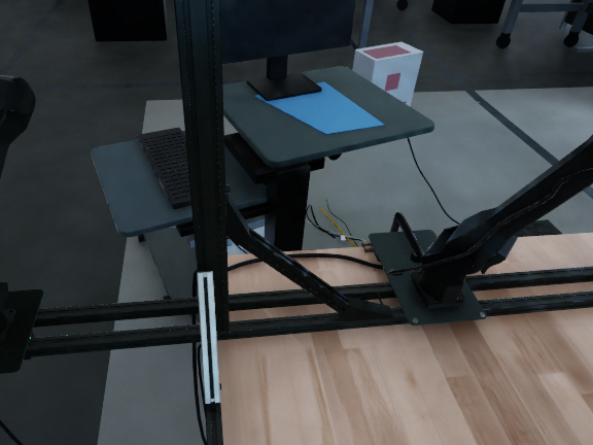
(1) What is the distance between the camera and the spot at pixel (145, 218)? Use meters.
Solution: 1.154 metres.
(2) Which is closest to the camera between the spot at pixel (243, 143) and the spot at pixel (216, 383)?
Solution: The spot at pixel (216, 383).
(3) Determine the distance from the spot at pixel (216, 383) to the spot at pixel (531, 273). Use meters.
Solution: 0.577 metres.
